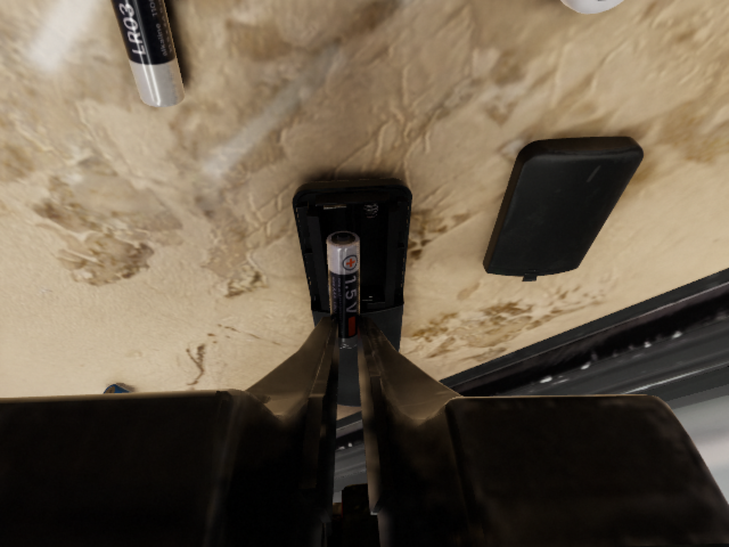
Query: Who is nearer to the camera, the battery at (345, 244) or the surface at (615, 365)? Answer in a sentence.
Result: The battery at (345, 244) is the nearer one.
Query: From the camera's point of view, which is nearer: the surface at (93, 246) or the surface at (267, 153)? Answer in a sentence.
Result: It's the surface at (267, 153).
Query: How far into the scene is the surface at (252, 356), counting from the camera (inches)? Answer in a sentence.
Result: It's roughly 8.3 inches from the lens.
